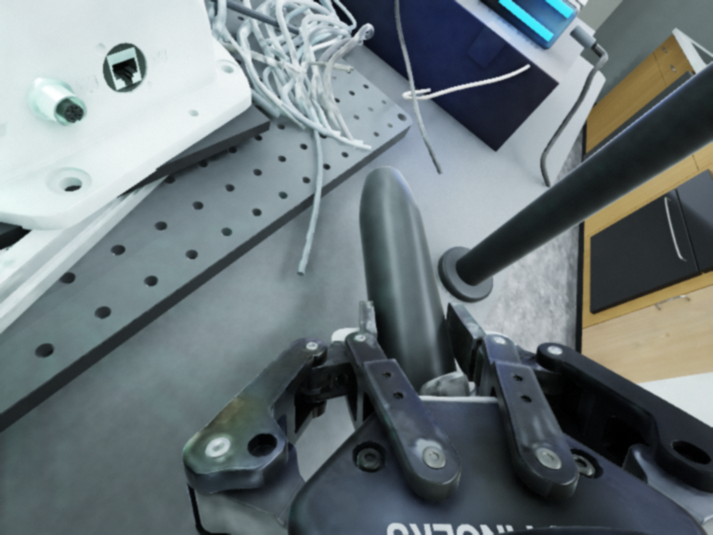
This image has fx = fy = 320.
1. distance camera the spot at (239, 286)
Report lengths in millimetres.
203 mm
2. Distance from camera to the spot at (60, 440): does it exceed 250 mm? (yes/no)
no
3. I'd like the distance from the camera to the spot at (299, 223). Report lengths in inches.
9.5 in
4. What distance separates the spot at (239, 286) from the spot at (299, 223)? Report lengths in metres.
0.068 m
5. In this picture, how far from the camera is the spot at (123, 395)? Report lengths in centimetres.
15.7 cm
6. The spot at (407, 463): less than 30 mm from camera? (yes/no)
no
